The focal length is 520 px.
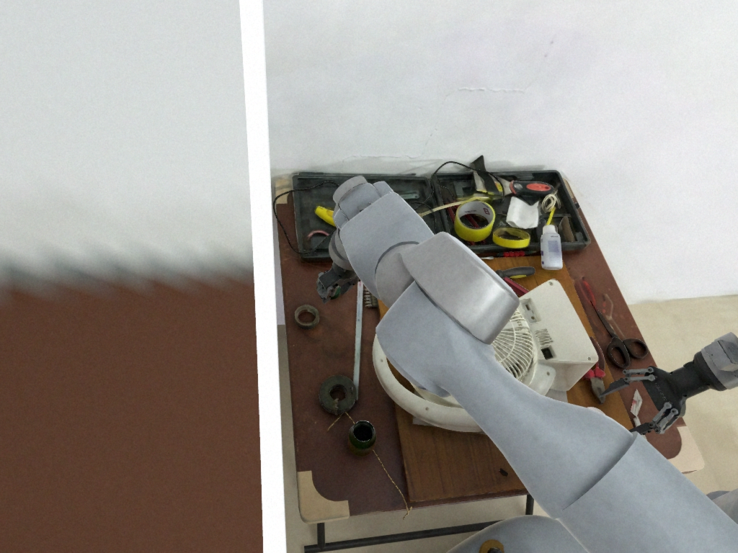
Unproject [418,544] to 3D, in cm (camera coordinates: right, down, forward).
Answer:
(14.3, 77.5, 151.4)

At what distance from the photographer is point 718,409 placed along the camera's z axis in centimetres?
188.6

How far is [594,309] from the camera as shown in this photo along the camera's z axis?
45.58 inches

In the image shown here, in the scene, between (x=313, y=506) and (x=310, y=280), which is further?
(x=310, y=280)

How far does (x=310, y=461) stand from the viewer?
90.0 centimetres

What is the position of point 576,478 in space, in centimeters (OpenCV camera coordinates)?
(14.2, 13.8, 35.9)

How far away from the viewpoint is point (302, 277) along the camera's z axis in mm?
1113

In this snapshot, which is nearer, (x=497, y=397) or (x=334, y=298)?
(x=497, y=397)

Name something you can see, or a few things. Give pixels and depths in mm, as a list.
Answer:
- narrow yellow tape roll (505, 228): 1241 mm
- dark stacked rings (344, 384): 969 mm
- large yellow tape roll (487, 215): 1228 mm
- white bottle (554, 261): 1162 mm
- green jar (359, 431): 934 mm
- scraper (529, 189): 1298 mm

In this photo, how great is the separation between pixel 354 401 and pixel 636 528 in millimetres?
650

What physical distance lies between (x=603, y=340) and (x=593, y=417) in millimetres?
807

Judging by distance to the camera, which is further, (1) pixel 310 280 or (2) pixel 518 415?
(1) pixel 310 280

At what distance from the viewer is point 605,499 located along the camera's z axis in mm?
347

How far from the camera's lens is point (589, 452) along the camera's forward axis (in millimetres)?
362

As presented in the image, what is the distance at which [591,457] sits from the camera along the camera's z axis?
36.0 centimetres

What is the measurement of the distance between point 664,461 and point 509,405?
111 mm

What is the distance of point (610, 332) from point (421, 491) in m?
0.55

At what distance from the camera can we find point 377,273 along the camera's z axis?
0.54 m
